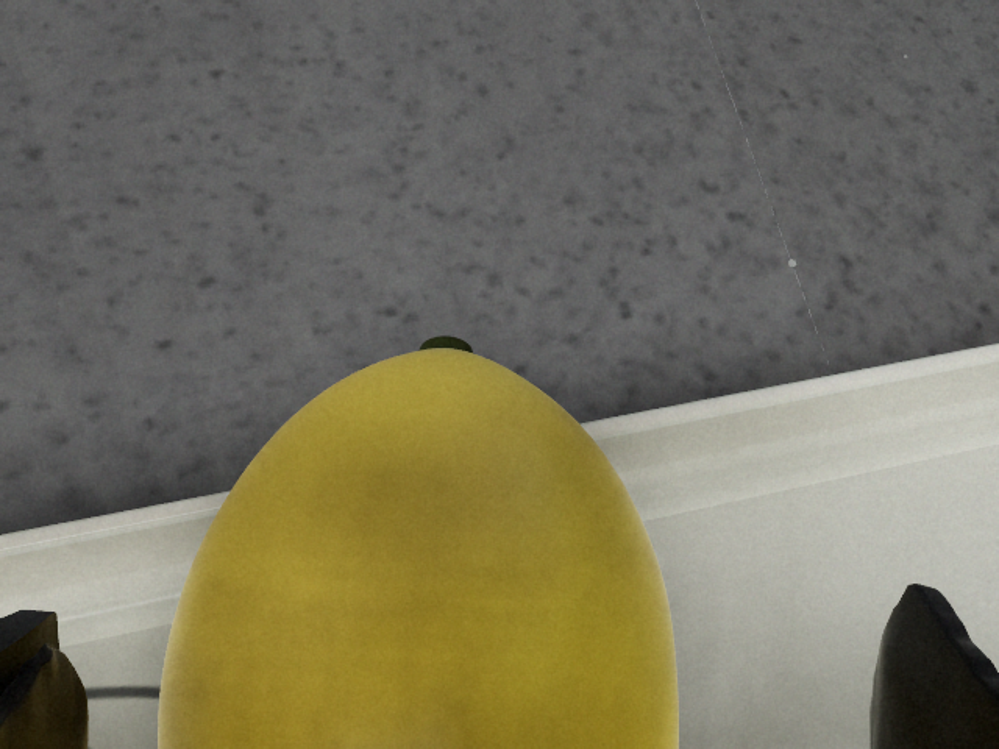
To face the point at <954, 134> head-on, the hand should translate 9.7cm right and 4.9cm up.
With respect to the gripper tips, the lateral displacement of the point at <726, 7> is 4.9cm right.
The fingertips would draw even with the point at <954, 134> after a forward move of 14.2cm.
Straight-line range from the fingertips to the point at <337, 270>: 10.5cm.
